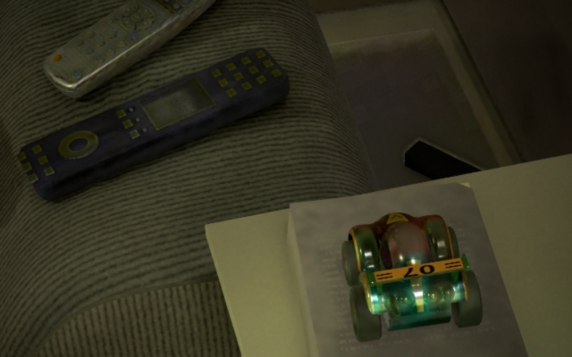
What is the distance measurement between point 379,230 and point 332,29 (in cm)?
146.6

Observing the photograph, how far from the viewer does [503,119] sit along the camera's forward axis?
1.972m

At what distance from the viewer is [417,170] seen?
1977mm

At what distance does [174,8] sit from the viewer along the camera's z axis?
1.067 metres

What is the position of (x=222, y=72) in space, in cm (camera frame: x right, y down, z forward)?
(-4.7, -7.7, 102.8)

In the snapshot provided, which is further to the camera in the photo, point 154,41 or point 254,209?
point 154,41

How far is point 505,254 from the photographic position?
0.818 meters

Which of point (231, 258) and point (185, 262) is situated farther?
point (185, 262)

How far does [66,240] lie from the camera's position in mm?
955

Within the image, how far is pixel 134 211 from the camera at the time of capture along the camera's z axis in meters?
0.962

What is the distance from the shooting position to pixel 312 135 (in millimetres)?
1022

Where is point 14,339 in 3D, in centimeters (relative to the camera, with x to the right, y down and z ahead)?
(-18.5, 11.0, 95.9)

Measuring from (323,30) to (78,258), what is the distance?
129.7 cm

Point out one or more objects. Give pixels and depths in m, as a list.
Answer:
- silver remote control [105,45]: 1.053 m
- toy car [415,279]: 0.714 m
- dark remote control [184,108]: 1.004 m

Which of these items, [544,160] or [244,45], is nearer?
[544,160]

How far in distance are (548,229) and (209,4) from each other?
0.366 m

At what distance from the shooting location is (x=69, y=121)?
104.7cm

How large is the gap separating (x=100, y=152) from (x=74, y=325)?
0.414ft
